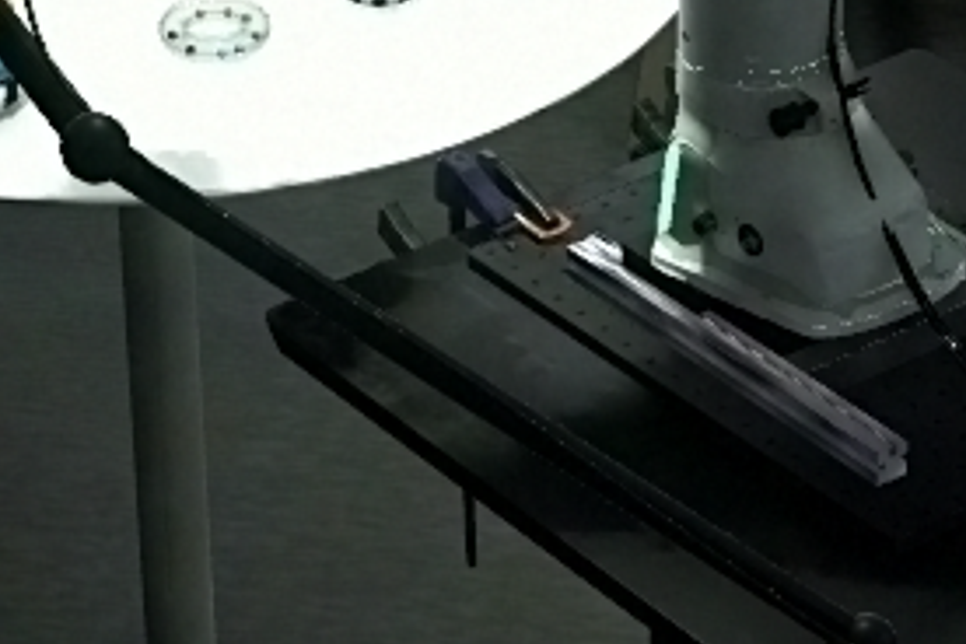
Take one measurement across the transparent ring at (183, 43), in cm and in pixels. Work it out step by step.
Actual span ≈ 8.4 cm
Edges: (158, 28), (272, 28)
Apparent span = 272 - 158 = 114 px
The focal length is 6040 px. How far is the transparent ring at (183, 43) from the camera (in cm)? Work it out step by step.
Depth = focal length × actual span / apparent span = 6040 × 8.4 / 114 = 445.1 cm
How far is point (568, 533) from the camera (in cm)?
393.0
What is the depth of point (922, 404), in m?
4.02
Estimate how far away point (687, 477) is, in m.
3.98
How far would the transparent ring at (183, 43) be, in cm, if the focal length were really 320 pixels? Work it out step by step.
Depth = focal length × actual span / apparent span = 320 × 8.4 / 114 = 23.6 cm
